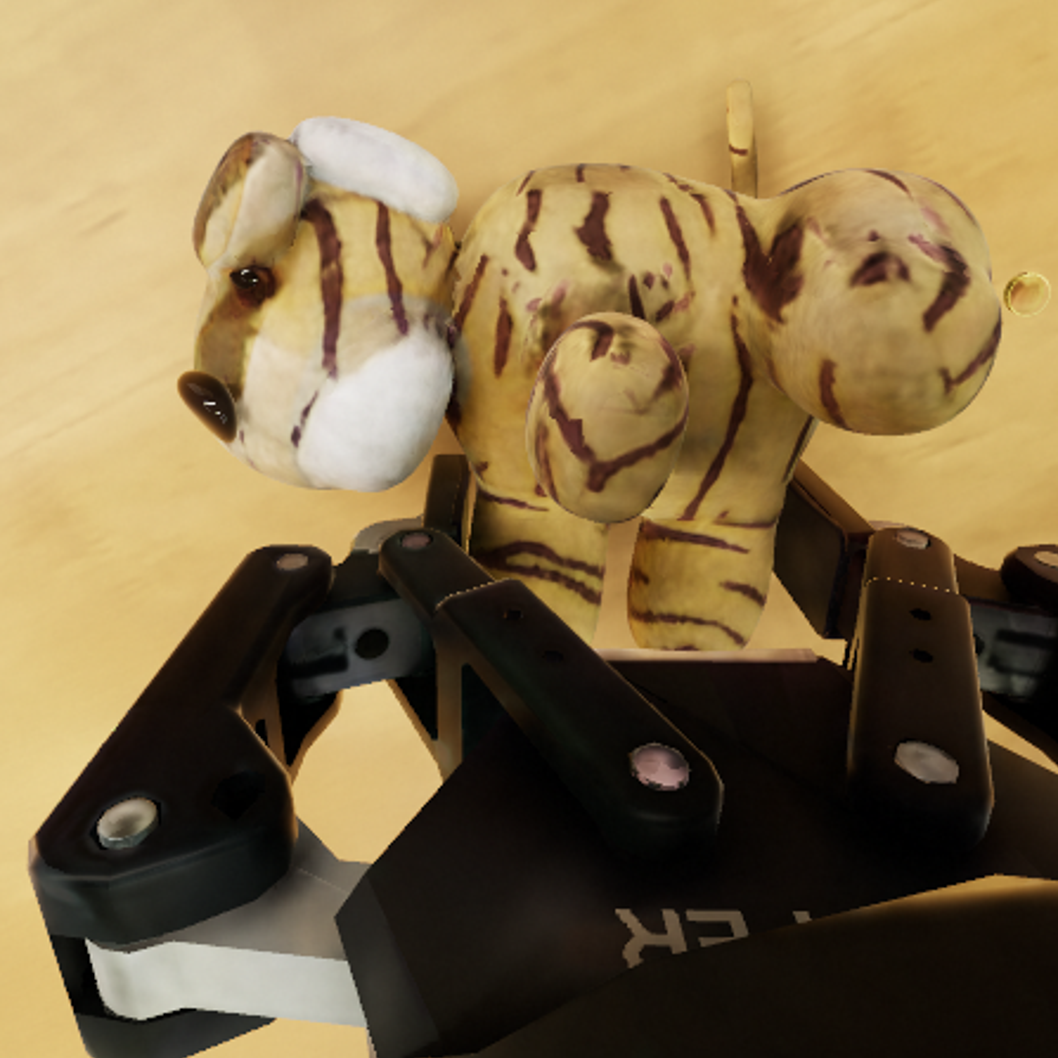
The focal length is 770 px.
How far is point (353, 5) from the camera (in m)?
0.169
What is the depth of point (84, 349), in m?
0.184
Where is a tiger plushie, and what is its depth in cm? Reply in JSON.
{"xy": [678, 384], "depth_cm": 9.3}
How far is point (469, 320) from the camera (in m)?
0.135
